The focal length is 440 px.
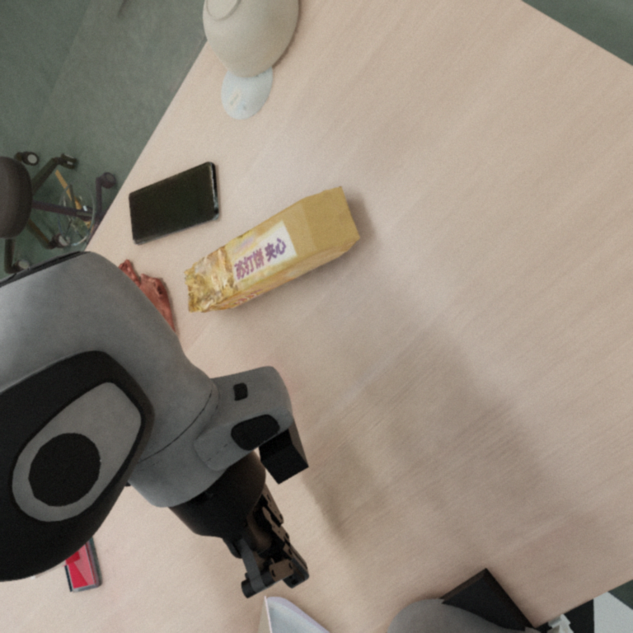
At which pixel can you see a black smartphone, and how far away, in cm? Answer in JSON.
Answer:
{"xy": [183, 205], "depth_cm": 56.9}

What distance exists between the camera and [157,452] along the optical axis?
281 millimetres

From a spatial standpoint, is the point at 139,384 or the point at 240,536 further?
the point at 240,536

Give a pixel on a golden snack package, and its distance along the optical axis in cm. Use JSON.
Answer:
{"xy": [315, 232], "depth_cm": 42.1}

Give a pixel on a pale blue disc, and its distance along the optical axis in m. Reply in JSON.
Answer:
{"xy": [247, 101], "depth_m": 0.519}

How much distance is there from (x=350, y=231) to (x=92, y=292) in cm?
24.3

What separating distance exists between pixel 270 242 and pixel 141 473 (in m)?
0.249

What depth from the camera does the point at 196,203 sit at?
21.89 inches

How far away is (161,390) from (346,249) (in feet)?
0.758

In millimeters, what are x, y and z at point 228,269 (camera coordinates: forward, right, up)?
(477, -95, 52)

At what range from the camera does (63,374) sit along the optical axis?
22.1 centimetres

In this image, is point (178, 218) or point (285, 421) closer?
point (285, 421)

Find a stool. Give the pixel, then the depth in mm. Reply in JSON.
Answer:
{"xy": [18, 193], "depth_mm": 1438}

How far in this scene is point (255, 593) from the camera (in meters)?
0.324

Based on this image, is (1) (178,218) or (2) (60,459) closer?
(2) (60,459)

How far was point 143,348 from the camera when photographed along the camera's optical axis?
268 millimetres

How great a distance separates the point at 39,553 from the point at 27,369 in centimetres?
8.5

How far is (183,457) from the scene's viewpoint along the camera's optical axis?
28.9 cm

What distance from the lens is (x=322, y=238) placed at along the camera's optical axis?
0.420 meters

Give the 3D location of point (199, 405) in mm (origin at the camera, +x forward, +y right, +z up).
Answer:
(297, -79, -60)

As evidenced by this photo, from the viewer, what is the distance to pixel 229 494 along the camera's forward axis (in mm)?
319
